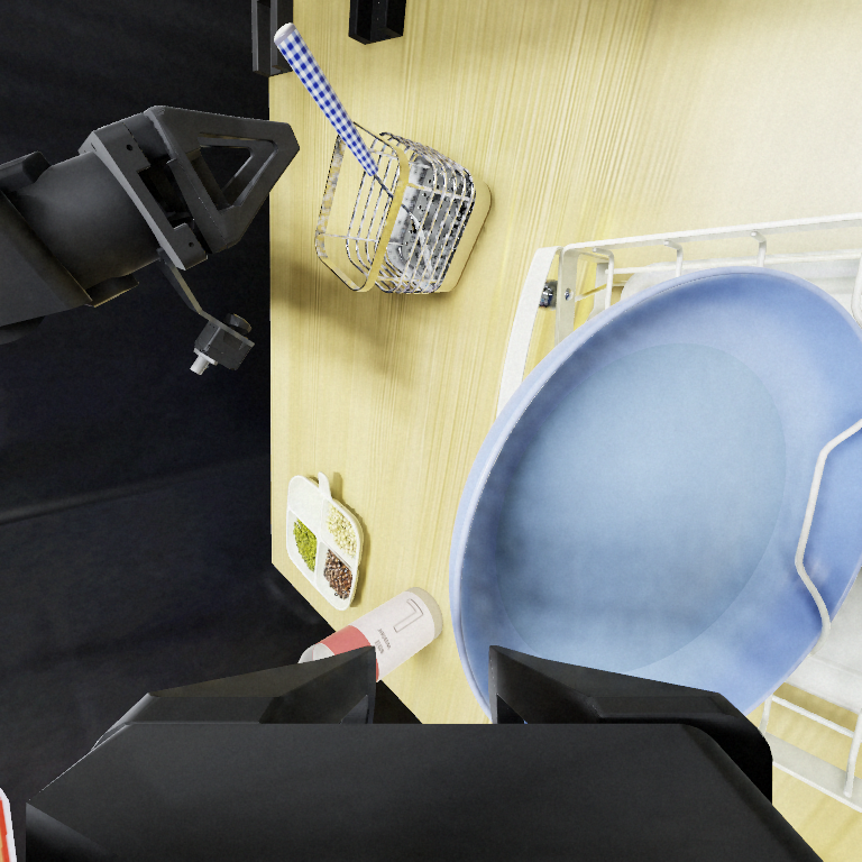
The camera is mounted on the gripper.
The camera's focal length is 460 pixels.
the metal cutlery basket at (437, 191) depth along approach from the gripper tips (meters): 0.200
lateral gap from the jaws to the dish rack at (521, 336) (meters): right: 0.046
shift to point the fingers at the spoon at (351, 136) (meters): left: 0.054; up: 0.263
closest to claw, the surface at (734, 644) or the surface at (433, 372): surface at (734, 644)
shift to point the fingers at the metal cutlery basket (meters): right: 0.004; up: 0.233
